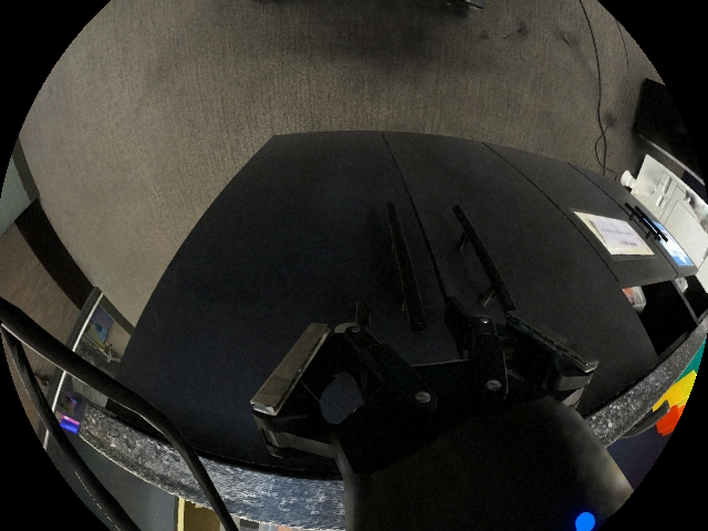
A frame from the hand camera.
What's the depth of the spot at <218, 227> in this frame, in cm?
30cm
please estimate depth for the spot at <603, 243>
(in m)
0.28m
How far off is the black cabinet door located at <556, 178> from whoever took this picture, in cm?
48cm
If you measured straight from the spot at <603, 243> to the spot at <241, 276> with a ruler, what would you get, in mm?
563mm
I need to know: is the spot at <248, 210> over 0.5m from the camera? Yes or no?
No
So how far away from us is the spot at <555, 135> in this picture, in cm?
65cm
